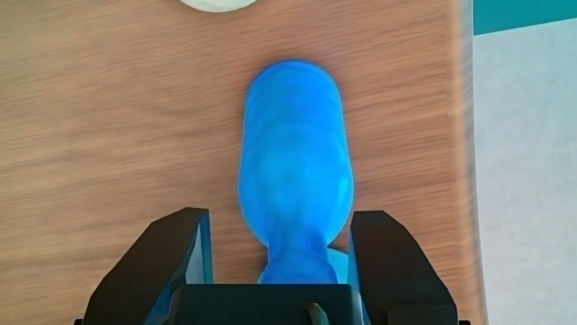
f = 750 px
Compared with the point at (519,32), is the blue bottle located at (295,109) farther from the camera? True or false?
False.
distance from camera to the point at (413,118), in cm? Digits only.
26.4
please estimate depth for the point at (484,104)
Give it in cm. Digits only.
103.1
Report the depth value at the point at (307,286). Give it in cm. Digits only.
11.1
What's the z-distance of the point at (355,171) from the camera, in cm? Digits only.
27.5
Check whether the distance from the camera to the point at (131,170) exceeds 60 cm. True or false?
False.
